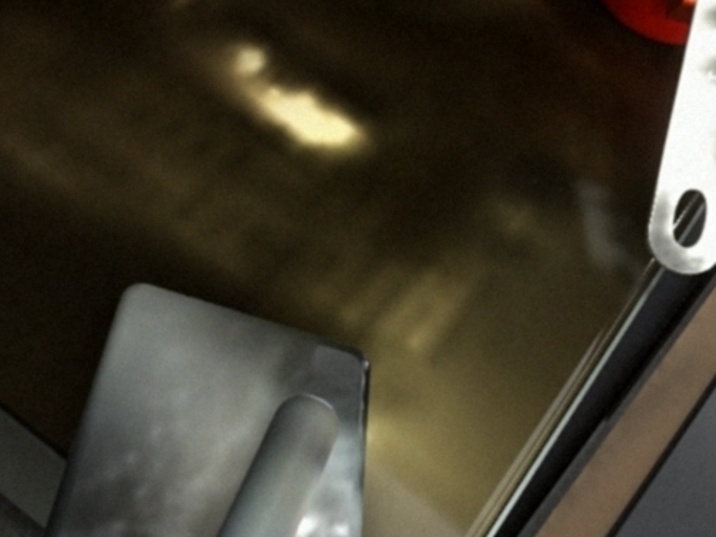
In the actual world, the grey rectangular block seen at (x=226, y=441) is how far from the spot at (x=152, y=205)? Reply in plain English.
That's roughly 57 millimetres.

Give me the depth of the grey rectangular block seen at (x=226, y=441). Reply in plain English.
138 millimetres, roughly.

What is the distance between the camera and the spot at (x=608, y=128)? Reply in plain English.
That's 203 millimetres.

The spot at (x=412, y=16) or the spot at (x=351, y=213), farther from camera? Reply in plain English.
That's the spot at (x=412, y=16).

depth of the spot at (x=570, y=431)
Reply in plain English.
About 391 millimetres from the camera.

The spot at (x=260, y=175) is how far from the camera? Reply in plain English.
Depth: 180 millimetres.

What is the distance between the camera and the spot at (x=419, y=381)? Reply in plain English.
It's about 165 millimetres away.

